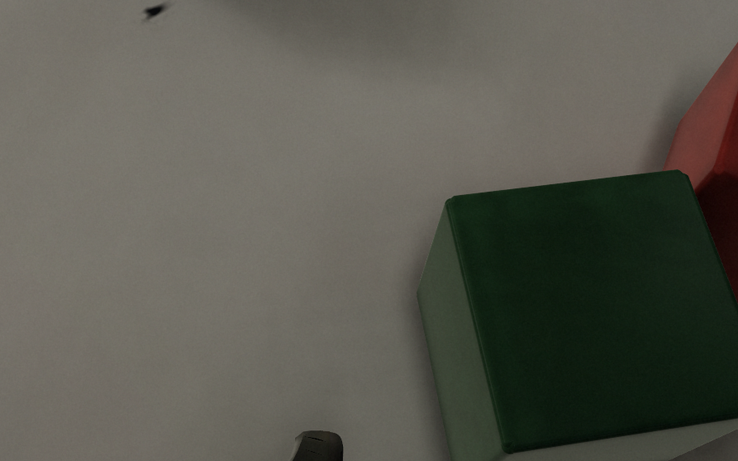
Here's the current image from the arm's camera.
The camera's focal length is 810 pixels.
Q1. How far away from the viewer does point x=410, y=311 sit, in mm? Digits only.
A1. 197

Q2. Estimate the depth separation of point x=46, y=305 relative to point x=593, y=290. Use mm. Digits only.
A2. 44

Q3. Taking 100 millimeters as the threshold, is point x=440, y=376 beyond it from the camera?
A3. Yes.

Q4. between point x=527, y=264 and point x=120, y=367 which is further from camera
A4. point x=120, y=367

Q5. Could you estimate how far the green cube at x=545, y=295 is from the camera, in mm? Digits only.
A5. 147

